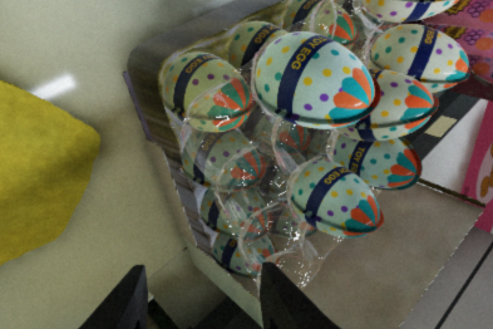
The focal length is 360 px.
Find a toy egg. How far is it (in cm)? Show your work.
Position in the image: (329, 194)
Endpoints: (324, 232), (353, 173)
Size in the image = sqrt((353 - 324)**2 + (232 - 173)**2) = 66 px
Actual size ~ 4.5 cm
Distance from the camera = focal length * actual size / size in the image = 360 * 4.5 / 66 = 24.5 cm
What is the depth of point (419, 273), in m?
0.308
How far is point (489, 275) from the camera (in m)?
0.676
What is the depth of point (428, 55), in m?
0.243
